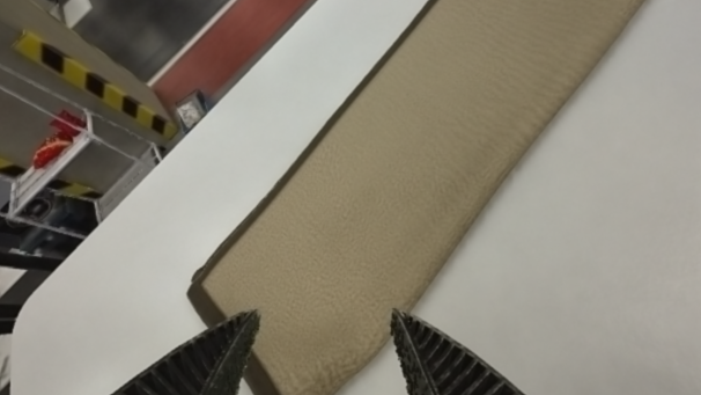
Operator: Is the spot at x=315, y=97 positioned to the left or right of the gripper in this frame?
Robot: left
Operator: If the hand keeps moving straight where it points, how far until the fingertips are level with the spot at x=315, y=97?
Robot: 23.1 cm
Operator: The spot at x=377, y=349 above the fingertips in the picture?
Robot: nope
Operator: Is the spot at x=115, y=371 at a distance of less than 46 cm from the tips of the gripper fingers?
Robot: yep
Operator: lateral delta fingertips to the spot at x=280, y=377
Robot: left: 3.5 cm
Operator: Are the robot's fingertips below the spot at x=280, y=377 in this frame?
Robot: nope
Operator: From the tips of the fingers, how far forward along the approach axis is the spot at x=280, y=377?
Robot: 4.3 cm
